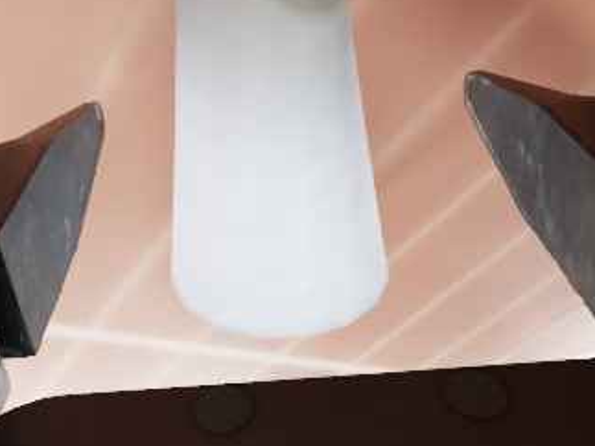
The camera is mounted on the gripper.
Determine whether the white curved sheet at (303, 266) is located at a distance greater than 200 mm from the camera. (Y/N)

N

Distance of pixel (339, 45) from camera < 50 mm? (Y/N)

N

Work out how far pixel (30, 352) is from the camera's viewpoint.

86 mm

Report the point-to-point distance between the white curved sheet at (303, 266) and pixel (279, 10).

66 mm

